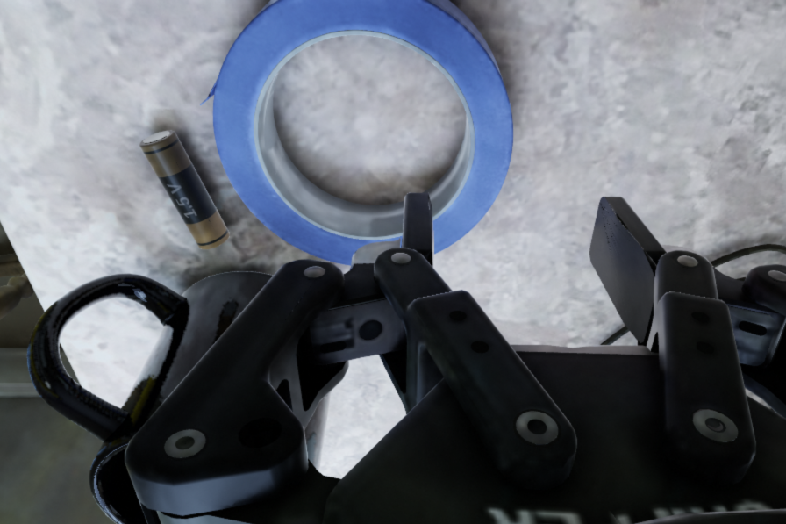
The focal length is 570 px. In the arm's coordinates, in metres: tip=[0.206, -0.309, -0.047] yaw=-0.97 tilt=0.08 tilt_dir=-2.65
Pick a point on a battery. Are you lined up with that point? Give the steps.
Battery: at (203, 222)
Spot straight below the gripper: (492, 156)
Gap right in the image ≈ -0.117 m
Gap up in the image ≈ -0.038 m
Image right, in the arm's axes = (cos(yaw), sin(yaw)) = (cos(-0.97), sin(-0.97)) = (0.565, -0.825)
Image up, in the arm's axes = (-sin(yaw), cos(yaw)) = (0.825, 0.565)
Move = gap right × image right + gap up × image up = -0.117 × (0.565, -0.825) + (-0.038) × (0.825, 0.565) = (-0.097, 0.075) m
New position = tip + move = (0.206, -0.309) + (-0.097, 0.075) = (0.109, -0.234) m
Length of the move = √((-0.097)² + 0.075²) = 0.123 m
Lined up (within 0.02 m)? 0.123 ≥ 0.02, so no
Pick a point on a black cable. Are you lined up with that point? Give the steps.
Black cable: at (782, 248)
Spot straight below the gripper: (492, 156)
Gap right in the image ≈ 0.146 m
Gap up in the image ≈ -0.051 m
Image right, in the arm's axes = (cos(yaw), sin(yaw)) = (cos(-0.97), sin(-0.97)) = (0.565, -0.825)
Image up, in the arm's axes = (-sin(yaw), cos(yaw)) = (0.825, 0.565)
Move = gap right × image right + gap up × image up = 0.146 × (0.565, -0.825) + (-0.051) × (0.825, 0.565) = (0.040, -0.149) m
New position = tip + move = (0.206, -0.309) + (0.040, -0.149) = (0.246, -0.458) m
Length of the move = √(0.040² + (-0.149)²) = 0.154 m
Lined up (within 0.02 m)? 0.154 ≥ 0.02, so no
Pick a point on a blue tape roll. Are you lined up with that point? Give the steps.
Blue tape roll: at (261, 158)
Spot straight below the gripper: (492, 156)
Gap right in the image ≈ -0.086 m
Gap up in the image ≈ -0.003 m
Image right, in the arm's axes = (cos(yaw), sin(yaw)) = (cos(-0.97), sin(-0.97)) = (0.565, -0.825)
Image up, in the arm's axes = (-sin(yaw), cos(yaw)) = (0.825, 0.565)
Move = gap right × image right + gap up × image up = -0.086 × (0.565, -0.825) + (-0.003) × (0.825, 0.565) = (-0.051, 0.069) m
New position = tip + move = (0.206, -0.309) + (-0.051, 0.069) = (0.155, -0.240) m
Length of the move = √((-0.051)² + 0.069²) = 0.086 m
Lined up (within 0.02 m)? 0.086 ≥ 0.02, so no
